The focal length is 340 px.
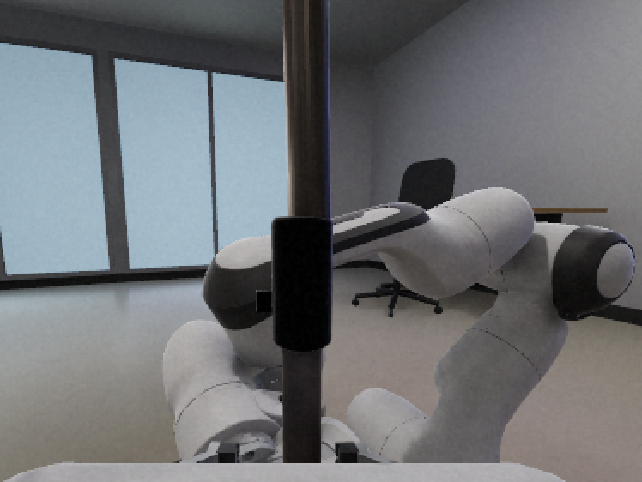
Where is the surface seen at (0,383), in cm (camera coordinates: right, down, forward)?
(-134.4, 59.8, 122.6)

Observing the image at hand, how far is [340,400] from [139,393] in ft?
2.560

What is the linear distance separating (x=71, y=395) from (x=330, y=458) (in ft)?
4.595

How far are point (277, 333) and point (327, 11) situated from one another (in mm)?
140

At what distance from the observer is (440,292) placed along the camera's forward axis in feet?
1.372

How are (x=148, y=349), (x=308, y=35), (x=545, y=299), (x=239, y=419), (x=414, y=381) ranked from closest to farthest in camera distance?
(x=308, y=35) → (x=239, y=419) → (x=545, y=299) → (x=414, y=381) → (x=148, y=349)

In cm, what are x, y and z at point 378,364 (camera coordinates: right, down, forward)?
(25.7, 58.6, 157.8)

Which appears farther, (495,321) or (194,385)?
(495,321)

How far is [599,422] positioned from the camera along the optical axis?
1185 millimetres

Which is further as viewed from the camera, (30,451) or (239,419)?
(30,451)

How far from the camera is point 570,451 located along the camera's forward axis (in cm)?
102.1

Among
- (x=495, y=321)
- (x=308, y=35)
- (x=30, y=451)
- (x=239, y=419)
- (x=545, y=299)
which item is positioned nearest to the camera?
(x=308, y=35)

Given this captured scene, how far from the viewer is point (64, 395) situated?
1163 mm

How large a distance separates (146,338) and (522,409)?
180.1 centimetres

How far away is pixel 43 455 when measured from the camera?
0.842 m

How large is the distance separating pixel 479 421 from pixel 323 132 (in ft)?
1.430

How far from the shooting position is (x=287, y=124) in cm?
15.3

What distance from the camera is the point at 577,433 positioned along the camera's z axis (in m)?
1.118

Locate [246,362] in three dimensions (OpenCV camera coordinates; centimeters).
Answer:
(-7.8, 12.6, 33.1)

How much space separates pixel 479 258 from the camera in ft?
1.357

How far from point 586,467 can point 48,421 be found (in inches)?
64.38

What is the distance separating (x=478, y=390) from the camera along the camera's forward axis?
17.87 inches
